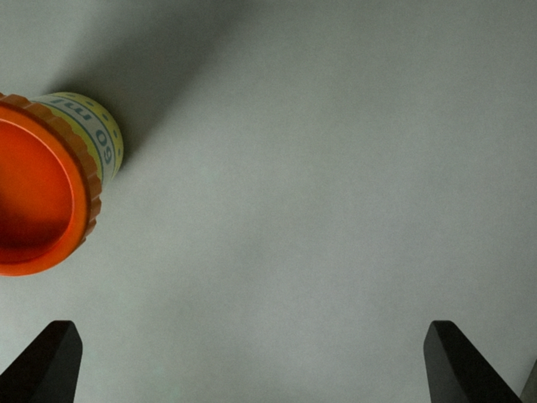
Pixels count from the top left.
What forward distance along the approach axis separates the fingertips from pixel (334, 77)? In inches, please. 3.8 in.
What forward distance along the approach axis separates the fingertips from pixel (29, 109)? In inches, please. 1.9 in.
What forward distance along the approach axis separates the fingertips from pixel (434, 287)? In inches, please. 2.7 in.
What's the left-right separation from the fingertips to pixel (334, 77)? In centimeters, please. 2.7 cm right.
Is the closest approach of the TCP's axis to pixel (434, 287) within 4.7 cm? Nope.
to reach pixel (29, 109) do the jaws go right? Nope.
